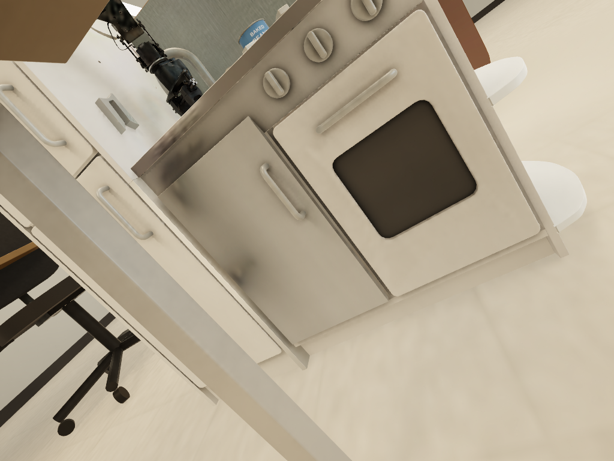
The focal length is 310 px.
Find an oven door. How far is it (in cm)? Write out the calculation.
Pixel: (417, 198)
Endpoints: (346, 67), (455, 270)
Apparent span = √((455 - 346)² + (270 - 67)²) = 230 px
Physical span ≈ 33.6 cm
Distance = focal length × physical span / apparent span = 310 × 33.6 / 230 = 45.3 cm
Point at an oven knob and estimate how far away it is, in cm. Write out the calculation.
Pixel: (321, 52)
Endpoints: (304, 45), (332, 45)
Apparent span = 332 - 304 = 28 px
Physical span ≈ 3.6 cm
Distance = focal length × physical span / apparent span = 310 × 3.6 / 28 = 39.9 cm
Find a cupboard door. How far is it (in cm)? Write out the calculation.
Pixel: (259, 228)
Endpoints: (203, 156), (348, 319)
Apparent span = √((348 - 203)² + (319 - 156)²) = 218 px
Physical span ≈ 37.1 cm
Distance = focal length × physical span / apparent span = 310 × 37.1 / 218 = 52.8 cm
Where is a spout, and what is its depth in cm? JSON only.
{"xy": [203, 75], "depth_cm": 64.5}
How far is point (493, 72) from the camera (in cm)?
47.8
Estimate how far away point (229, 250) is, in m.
0.547
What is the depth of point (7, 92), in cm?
48.3
